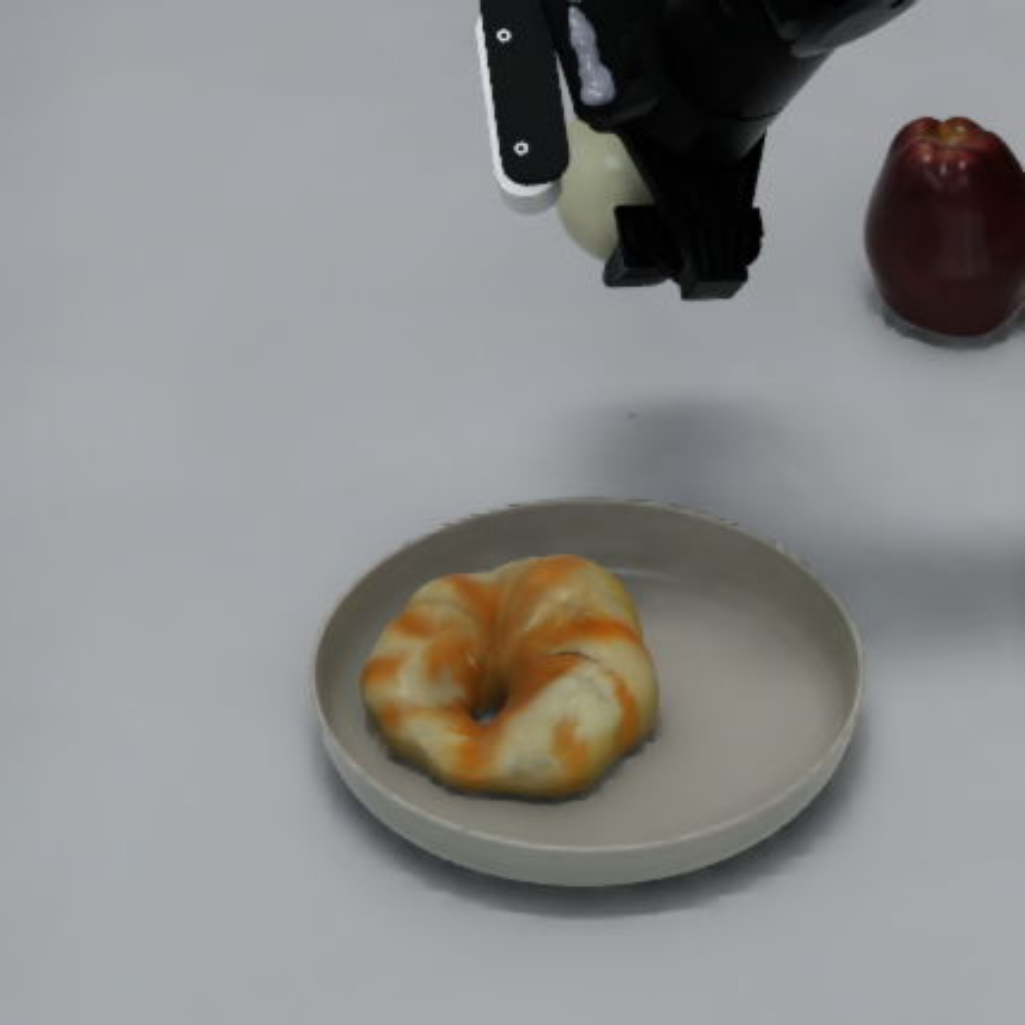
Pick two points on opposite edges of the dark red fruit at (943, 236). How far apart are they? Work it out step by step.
Real span ≈ 8.9 cm
Opposite edges: (943, 122), (943, 336)
Span in pixels = 336 − 122 = 214 px
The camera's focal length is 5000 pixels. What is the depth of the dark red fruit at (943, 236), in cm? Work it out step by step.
Distance from the camera = focal length × real span / span in pixels = 5000 × 8.9 / 214 = 207.9 cm
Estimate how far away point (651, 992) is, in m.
1.775
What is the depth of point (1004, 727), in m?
1.880
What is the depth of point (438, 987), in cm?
178.3
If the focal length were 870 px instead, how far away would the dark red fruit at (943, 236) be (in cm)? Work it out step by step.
Distance from the camera = focal length × real span / span in pixels = 870 × 8.9 / 214 = 36.2 cm
